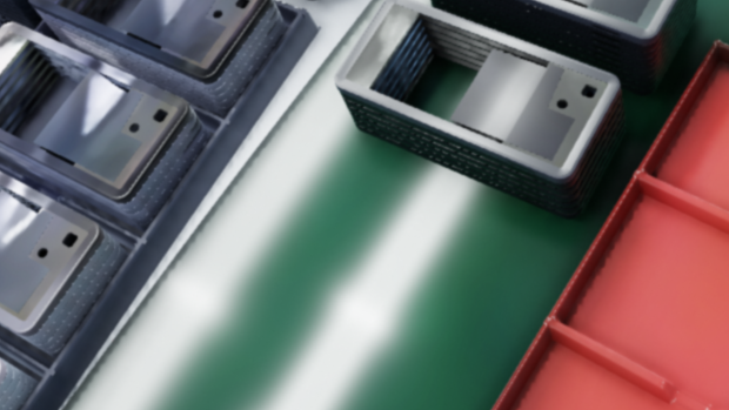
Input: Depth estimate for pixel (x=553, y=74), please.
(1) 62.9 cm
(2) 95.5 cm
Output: (1) 62.9 cm
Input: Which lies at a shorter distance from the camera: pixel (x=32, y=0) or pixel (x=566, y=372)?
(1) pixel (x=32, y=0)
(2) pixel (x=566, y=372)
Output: (2) pixel (x=566, y=372)
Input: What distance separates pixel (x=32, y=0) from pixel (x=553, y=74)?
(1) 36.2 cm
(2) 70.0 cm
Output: (1) 36.2 cm
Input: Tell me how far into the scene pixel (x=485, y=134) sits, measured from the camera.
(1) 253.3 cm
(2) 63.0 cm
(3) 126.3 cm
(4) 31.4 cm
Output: (2) 63.0 cm
